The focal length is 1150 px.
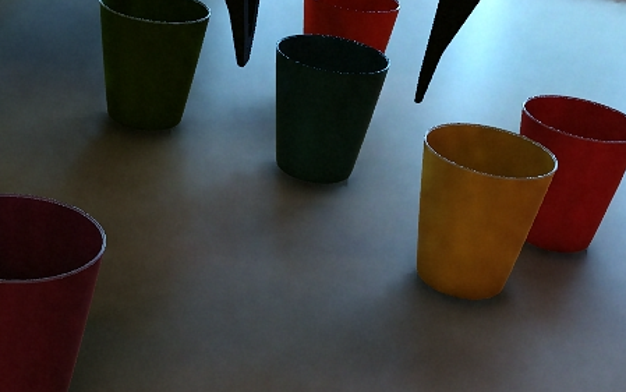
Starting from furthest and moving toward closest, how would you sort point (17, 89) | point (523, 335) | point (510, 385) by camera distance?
point (17, 89), point (523, 335), point (510, 385)

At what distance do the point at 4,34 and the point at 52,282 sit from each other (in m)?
0.555

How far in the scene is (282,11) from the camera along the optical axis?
1.154 m

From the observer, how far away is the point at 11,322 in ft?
1.514

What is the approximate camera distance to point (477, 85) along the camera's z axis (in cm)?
103.9

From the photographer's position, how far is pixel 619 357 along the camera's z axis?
0.642 meters

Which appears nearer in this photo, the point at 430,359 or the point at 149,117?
the point at 430,359

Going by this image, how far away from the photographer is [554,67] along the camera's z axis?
3.702 feet

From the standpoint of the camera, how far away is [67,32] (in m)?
0.993

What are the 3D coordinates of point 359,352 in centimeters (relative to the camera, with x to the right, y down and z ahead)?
(2.4, 8.2, 60.4)

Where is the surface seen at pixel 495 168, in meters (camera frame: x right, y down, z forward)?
(0.111, -0.017, 0.702)

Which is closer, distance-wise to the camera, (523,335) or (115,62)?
(523,335)

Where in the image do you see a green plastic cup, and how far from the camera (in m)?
(170, 41), 0.788 m

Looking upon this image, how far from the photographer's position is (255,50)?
3.376 ft

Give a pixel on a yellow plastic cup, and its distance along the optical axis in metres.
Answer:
(463, 182), 0.633 metres

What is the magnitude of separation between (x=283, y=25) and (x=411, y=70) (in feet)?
0.468

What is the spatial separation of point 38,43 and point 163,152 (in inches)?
8.80

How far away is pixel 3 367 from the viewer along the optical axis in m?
0.474

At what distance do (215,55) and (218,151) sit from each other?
0.686 ft
